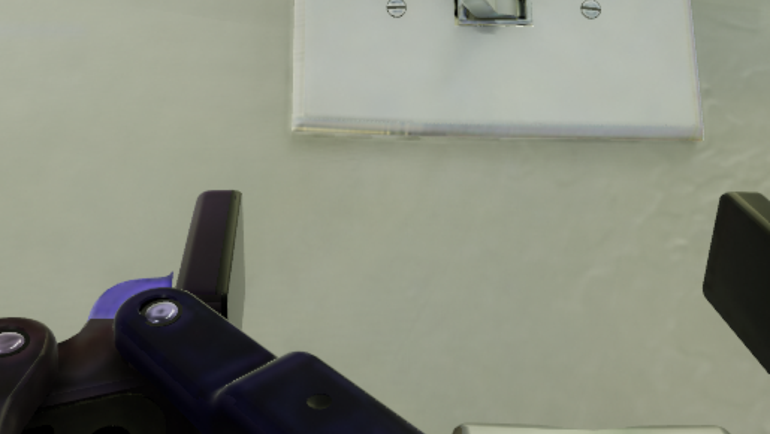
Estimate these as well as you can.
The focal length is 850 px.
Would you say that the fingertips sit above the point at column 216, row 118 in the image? No.
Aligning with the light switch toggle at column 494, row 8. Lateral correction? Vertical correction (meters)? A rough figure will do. 0.03 m right and 0.02 m up to line up with the light switch toggle at column 494, row 8.
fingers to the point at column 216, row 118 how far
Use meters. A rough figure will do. 0.11 m.
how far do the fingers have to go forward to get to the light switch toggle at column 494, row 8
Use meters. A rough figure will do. Around 0.10 m forward.
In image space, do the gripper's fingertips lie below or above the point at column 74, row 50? The gripper's fingertips appear below the point at column 74, row 50 in the image.
